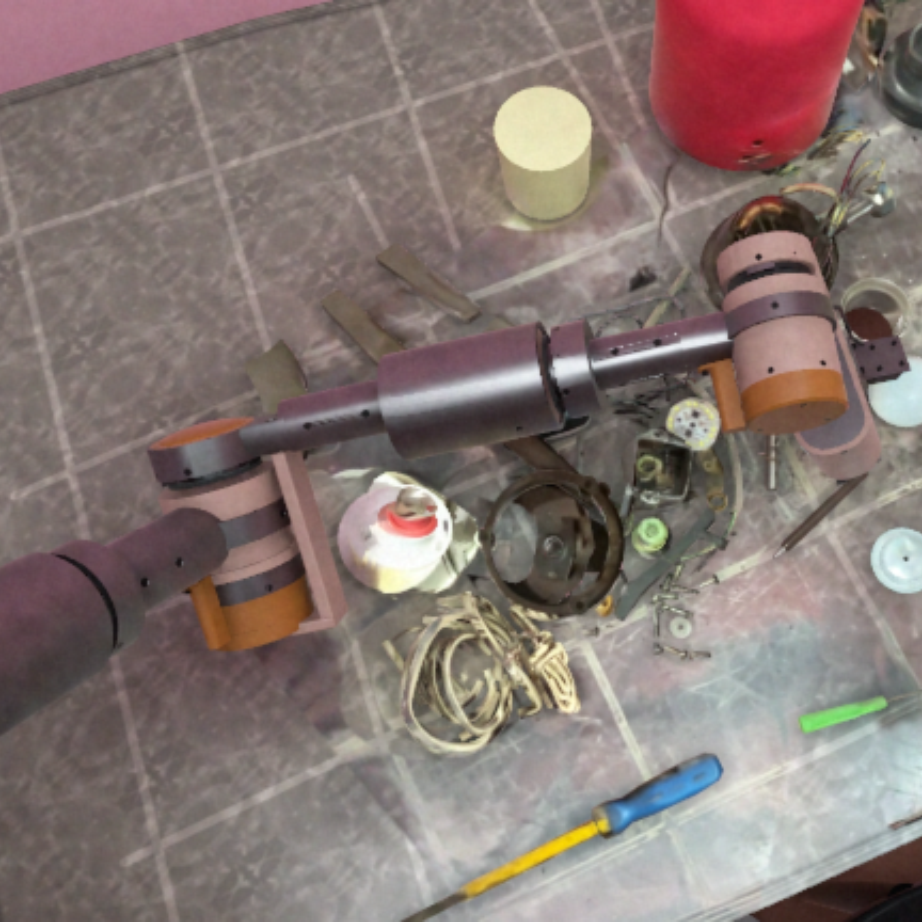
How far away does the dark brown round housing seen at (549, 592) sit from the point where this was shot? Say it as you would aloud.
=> Nine hundred twenty millimetres
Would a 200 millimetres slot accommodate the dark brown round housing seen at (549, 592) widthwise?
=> Yep
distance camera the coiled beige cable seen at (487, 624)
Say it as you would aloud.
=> Nine hundred one millimetres
